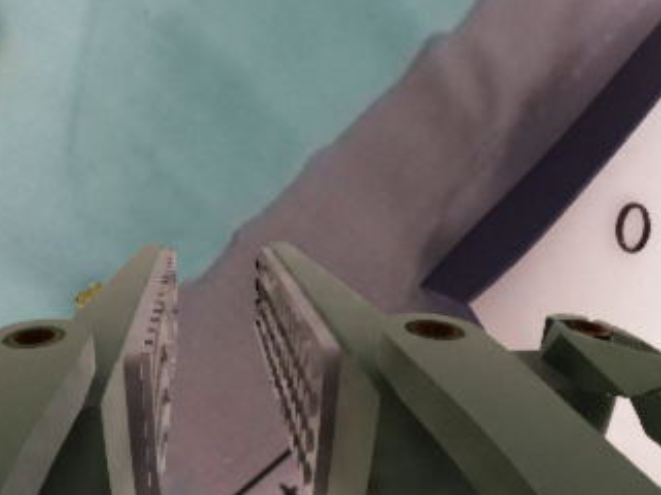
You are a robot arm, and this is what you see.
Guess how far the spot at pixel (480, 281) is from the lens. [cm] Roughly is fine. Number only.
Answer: 17
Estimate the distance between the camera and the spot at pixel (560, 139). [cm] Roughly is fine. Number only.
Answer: 20
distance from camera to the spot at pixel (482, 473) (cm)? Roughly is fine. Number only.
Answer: 3
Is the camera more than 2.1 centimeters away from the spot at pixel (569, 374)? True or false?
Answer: true
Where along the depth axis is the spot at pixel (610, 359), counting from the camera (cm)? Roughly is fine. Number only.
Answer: 5
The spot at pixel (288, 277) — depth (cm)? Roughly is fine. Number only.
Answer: 9
